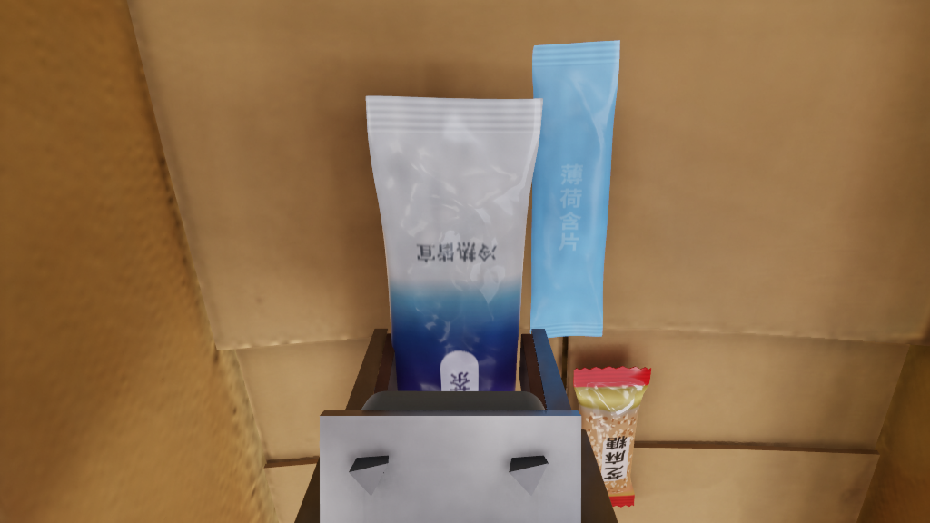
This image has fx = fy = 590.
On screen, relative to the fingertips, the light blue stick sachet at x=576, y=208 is higher.
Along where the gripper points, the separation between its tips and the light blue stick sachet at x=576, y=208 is 1.3 inches.
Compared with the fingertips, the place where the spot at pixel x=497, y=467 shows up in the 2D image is lower.
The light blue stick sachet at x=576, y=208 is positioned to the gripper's right.
